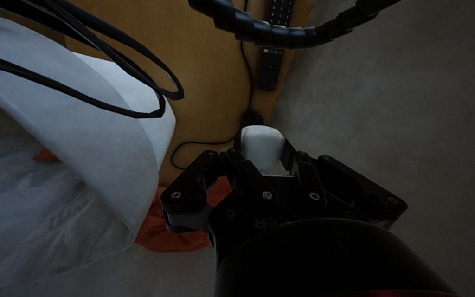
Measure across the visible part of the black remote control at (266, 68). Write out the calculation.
Actual span ≈ 4.9 cm
Edge pixels: (258, 67), (279, 71)
Span in the image = √((279 - 258)² + (71 - 67)²) = 21 px
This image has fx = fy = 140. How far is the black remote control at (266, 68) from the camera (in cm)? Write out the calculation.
Depth = focal length × actual span / span in the image = 140 × 4.9 / 21 = 32.7 cm
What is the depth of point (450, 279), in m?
0.11
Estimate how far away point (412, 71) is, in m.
0.15
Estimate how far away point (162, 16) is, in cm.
28.4
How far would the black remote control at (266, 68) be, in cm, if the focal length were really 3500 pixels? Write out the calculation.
Depth = focal length × actual span / span in the image = 3500 × 4.9 / 21 = 816.7 cm
